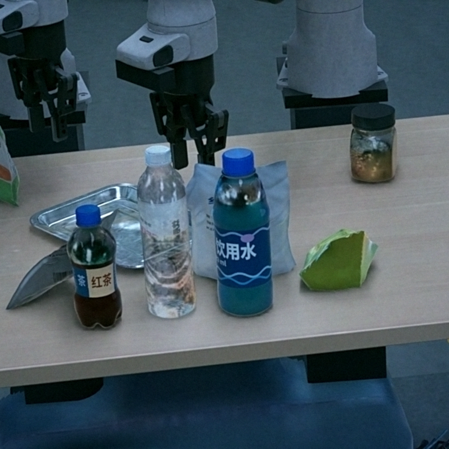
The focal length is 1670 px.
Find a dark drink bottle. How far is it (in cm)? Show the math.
Pixel: (103, 308)
Edges: (73, 276), (116, 272)
Size in pixels = √((116 - 73)² + (276 - 272)²) = 43 px
True size ≈ 5.2 cm
Depth = focal length × true size / size in pixels = 1670 × 5.2 / 43 = 202.0 cm
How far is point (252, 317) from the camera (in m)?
2.082
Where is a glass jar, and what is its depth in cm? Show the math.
Pixel: (372, 154)
Edges: (373, 131), (373, 181)
Size in pixels = 181 - 131 = 50 px
True size ≈ 7.4 cm
Depth = focal length × true size / size in pixels = 1670 × 7.4 / 50 = 247.2 cm
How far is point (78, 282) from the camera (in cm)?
205.3
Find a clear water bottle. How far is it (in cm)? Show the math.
Pixel: (180, 298)
Edges: (159, 165), (173, 318)
Size in pixels = √((173 - 159)² + (318 - 165)²) = 154 px
True size ≈ 19.8 cm
Depth = focal length × true size / size in pixels = 1670 × 19.8 / 154 = 214.7 cm
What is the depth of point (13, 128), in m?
2.757
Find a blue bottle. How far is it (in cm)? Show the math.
Pixel: (244, 295)
Edges: (238, 176), (248, 316)
Size in pixels = √((248 - 238)² + (316 - 176)²) = 140 px
True size ≈ 18.0 cm
Depth = focal length × true size / size in pixels = 1670 × 18.0 / 140 = 214.7 cm
